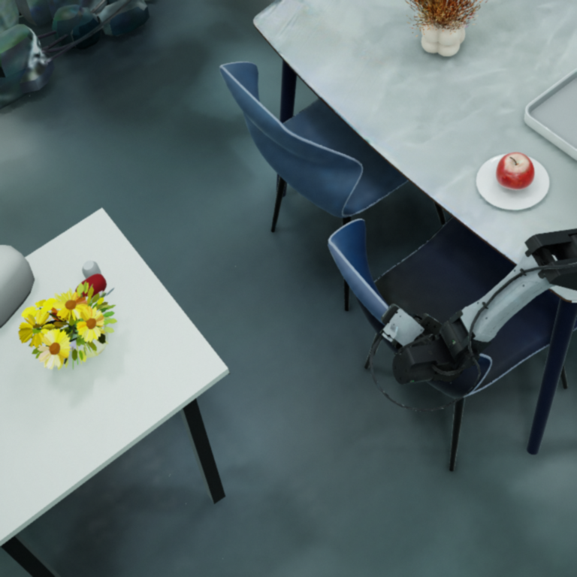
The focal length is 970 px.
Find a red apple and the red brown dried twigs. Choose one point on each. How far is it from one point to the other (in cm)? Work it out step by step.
Red apple: pixel (522, 174), depth ≈ 208.3 cm
Red brown dried twigs: pixel (442, 13), depth ≈ 224.2 cm
Difference in the image plane ≈ 41.5 cm
Depth difference = 224.2 − 208.3 = 15.9 cm
Distance = √(difference in the image plane² + depth difference²) = √(41.5² + 15.9²) = 44.4 cm
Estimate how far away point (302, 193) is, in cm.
250.1
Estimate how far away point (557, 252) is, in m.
1.690
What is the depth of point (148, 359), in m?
2.012
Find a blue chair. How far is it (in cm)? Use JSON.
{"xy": [360, 173], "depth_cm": 235.9}
